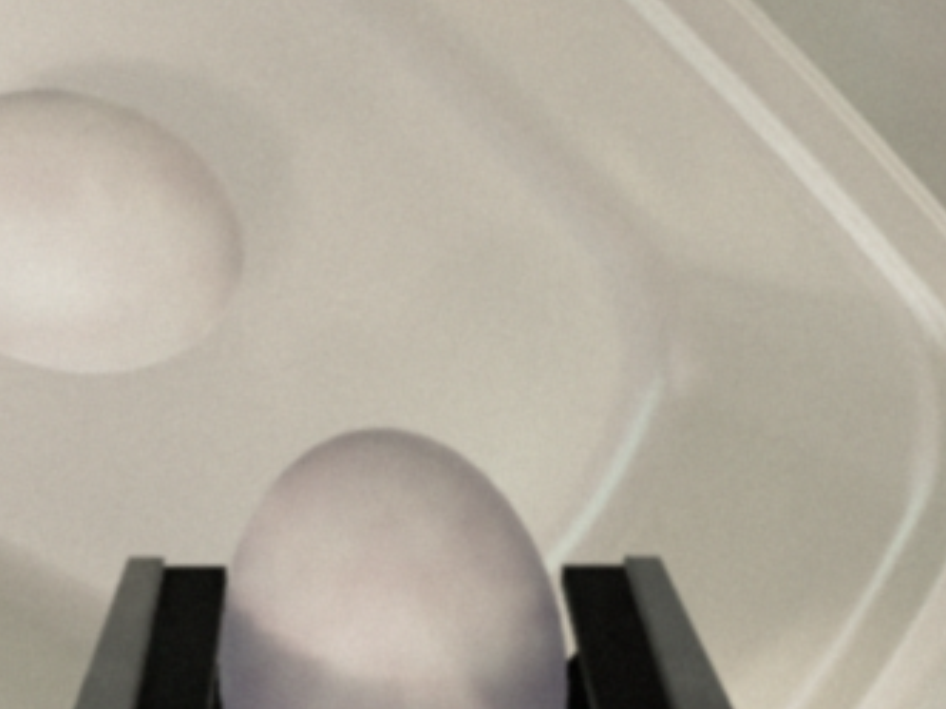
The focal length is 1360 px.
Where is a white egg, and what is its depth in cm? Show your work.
Position in the image: (400, 681)
Edge pixels: (220, 667), (567, 667)
Apparent size = 567 - 220 = 347 px
True size ~ 4.0 cm
Depth = focal length * true size / apparent size = 1360 * 4.0 / 347 = 15.7 cm
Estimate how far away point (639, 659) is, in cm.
14.8
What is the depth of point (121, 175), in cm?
19.2
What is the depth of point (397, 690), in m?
0.144
